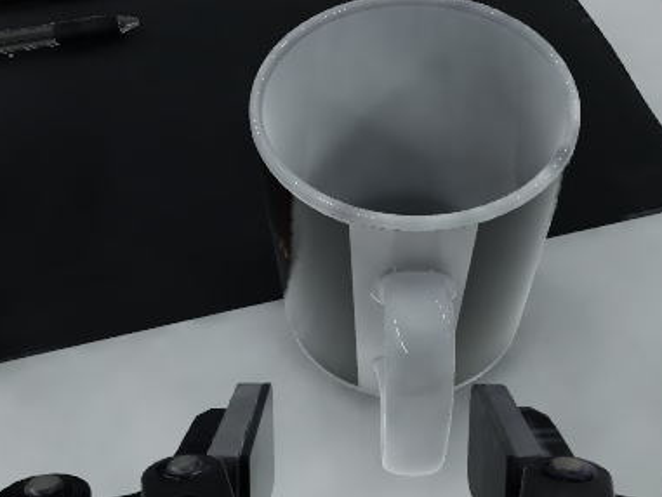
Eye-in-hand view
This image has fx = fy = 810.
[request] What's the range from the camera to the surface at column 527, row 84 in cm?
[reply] 24 centimetres.
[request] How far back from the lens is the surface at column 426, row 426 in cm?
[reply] 20 centimetres.
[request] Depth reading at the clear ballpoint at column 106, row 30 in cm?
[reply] 40 centimetres.
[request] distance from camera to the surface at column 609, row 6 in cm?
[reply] 41 centimetres.
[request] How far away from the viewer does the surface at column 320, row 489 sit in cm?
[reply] 26 centimetres.
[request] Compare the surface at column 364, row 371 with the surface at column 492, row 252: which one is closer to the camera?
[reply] The surface at column 492, row 252.
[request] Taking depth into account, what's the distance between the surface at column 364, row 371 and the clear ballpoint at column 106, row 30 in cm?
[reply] 23 centimetres.
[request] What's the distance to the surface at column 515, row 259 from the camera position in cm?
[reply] 22 centimetres.
